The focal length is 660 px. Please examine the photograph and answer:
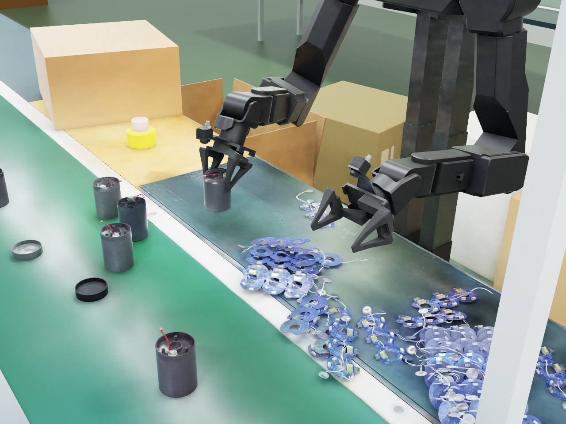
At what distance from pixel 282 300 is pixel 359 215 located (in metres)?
0.211

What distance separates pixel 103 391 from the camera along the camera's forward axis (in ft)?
3.283

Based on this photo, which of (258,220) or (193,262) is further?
(258,220)

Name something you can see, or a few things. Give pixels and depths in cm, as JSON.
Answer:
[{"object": "black round housing", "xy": [176, 350], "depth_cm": 97.1}, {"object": "carton", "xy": [136, 69], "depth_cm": 198.2}]

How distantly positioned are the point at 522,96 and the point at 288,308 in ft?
2.100

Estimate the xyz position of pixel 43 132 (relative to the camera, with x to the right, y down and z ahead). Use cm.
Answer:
(-71.5, -23.8, 196.4)

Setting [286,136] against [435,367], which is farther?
[286,136]

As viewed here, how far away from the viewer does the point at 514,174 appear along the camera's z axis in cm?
135.4

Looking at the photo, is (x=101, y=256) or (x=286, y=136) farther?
(x=286, y=136)

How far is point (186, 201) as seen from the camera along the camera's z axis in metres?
1.561

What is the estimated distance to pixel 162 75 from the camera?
2.023 meters

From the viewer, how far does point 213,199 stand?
4.636 ft

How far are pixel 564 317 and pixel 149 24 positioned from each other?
1.802 metres

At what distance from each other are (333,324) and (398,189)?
10.34 inches

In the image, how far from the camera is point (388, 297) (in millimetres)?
1225

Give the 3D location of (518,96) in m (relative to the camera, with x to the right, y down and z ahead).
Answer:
(0.471, -0.231, 1.318)

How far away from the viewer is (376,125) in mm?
3056

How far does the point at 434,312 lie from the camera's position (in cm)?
117.4
